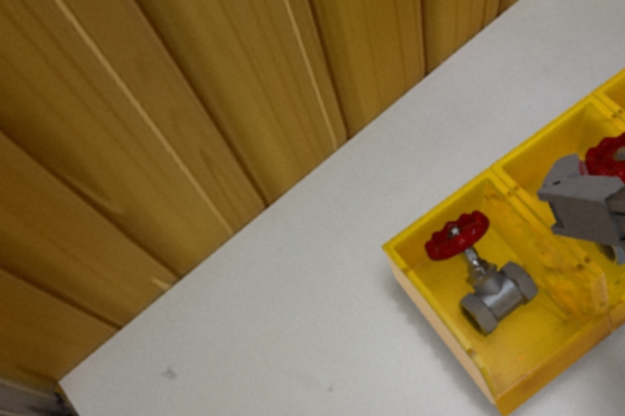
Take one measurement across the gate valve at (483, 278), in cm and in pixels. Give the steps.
Real size ≈ 9.8 cm
Opposite edges: (445, 224), (509, 314)
Size in pixels = √((509 - 445)² + (314 - 224)²) = 110 px
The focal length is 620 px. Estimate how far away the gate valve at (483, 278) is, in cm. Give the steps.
Depth = focal length × real size / size in pixels = 620 × 9.8 / 110 = 55.2 cm
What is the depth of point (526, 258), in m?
0.579
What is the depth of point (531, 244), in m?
0.549
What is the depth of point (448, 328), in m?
0.499
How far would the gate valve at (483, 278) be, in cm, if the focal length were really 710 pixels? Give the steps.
Depth = focal length × real size / size in pixels = 710 × 9.8 / 110 = 63.3 cm
